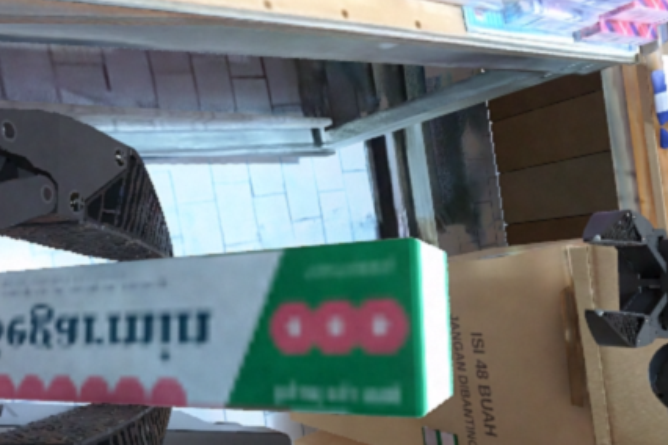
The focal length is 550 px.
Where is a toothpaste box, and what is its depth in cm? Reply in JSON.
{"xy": [184, 350], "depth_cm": 15.7}
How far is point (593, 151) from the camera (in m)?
1.711
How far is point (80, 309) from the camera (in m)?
0.175
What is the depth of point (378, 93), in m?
1.654
